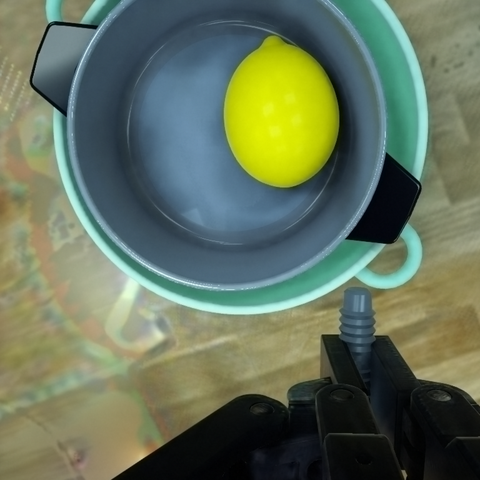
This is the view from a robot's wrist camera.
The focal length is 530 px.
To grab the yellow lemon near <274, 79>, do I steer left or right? Left
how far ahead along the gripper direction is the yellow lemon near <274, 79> 6.4 centimetres
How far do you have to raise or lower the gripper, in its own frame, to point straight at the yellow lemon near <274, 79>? Up: 9.0 centimetres
